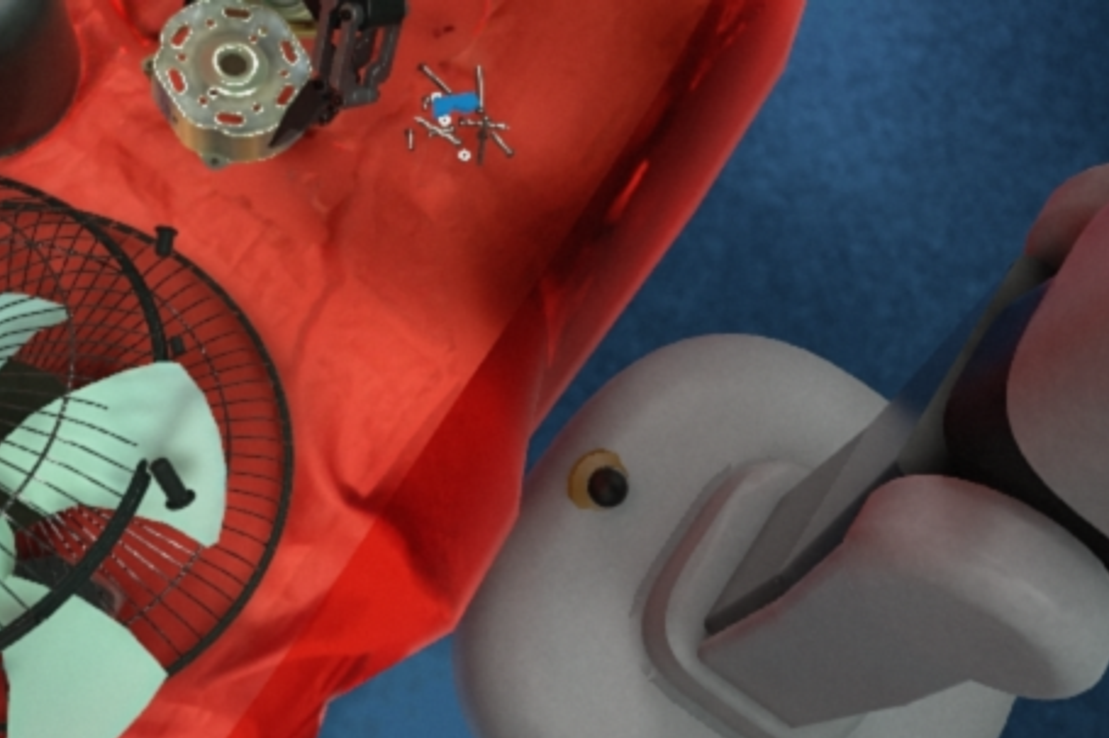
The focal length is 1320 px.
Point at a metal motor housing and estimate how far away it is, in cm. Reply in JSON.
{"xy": [237, 86], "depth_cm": 66.8}
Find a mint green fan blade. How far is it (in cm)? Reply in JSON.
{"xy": [98, 678], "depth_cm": 58.4}
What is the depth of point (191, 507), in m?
0.60
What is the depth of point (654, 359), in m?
1.36
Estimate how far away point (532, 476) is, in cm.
133.3
